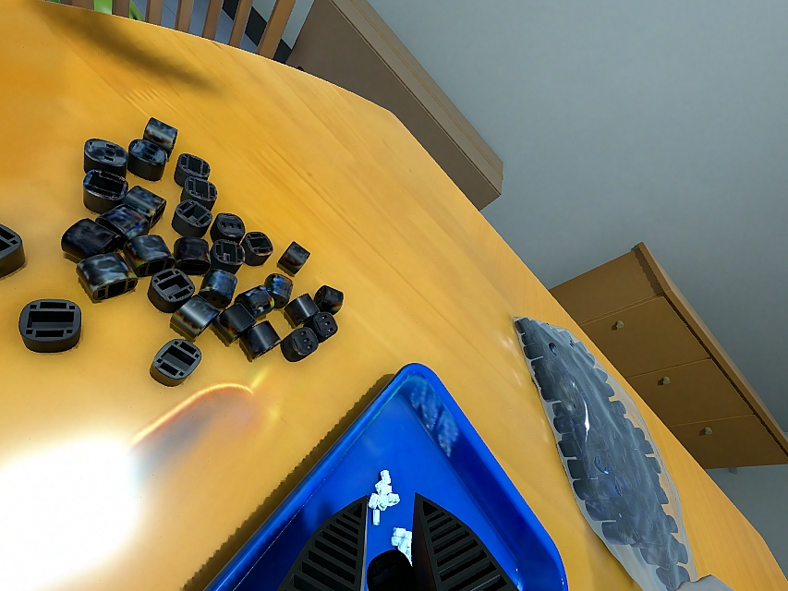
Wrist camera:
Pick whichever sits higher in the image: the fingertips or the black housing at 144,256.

The black housing at 144,256 is higher in the image.

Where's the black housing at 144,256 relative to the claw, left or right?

Left, I think.

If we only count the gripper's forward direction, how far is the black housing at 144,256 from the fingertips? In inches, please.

2.0in or so.

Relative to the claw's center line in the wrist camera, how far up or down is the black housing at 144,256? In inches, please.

Nudge it 3.3in up.

